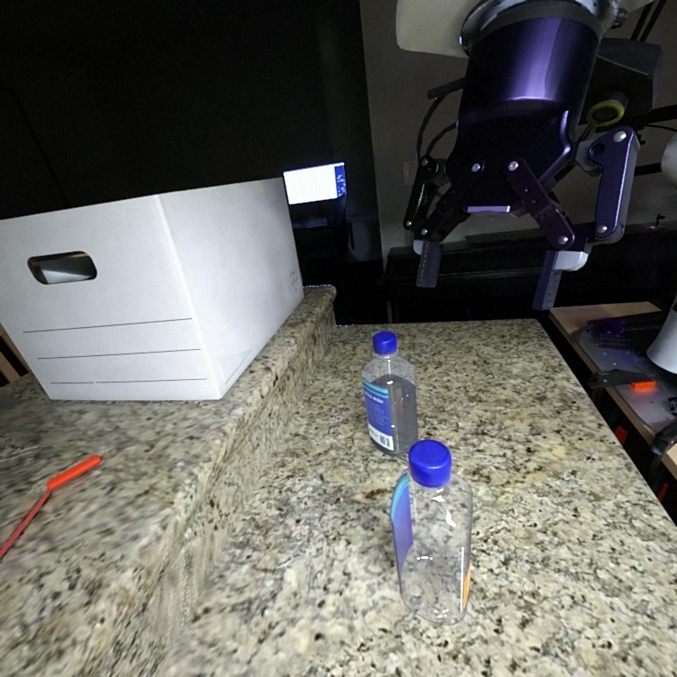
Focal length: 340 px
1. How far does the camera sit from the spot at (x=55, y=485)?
about 34.8 centimetres
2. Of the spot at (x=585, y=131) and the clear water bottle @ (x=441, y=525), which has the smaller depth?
the clear water bottle @ (x=441, y=525)
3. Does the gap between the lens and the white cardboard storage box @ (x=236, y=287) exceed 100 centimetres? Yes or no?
no
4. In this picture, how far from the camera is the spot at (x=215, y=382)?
about 44.6 centimetres
